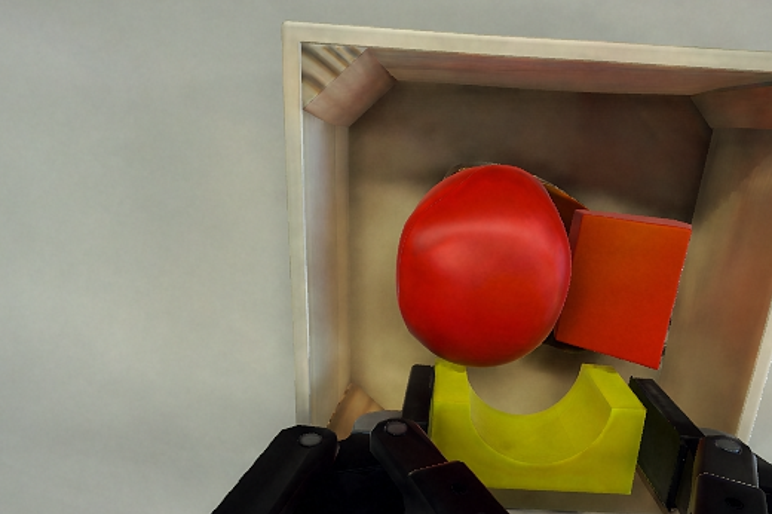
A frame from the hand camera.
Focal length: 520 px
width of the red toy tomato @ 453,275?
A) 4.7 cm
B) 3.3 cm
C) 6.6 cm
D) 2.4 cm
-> A)
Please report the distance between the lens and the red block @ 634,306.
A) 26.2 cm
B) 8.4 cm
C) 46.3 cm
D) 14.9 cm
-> D)
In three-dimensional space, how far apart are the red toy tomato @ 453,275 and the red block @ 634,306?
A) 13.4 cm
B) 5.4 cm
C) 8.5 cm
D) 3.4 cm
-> B)
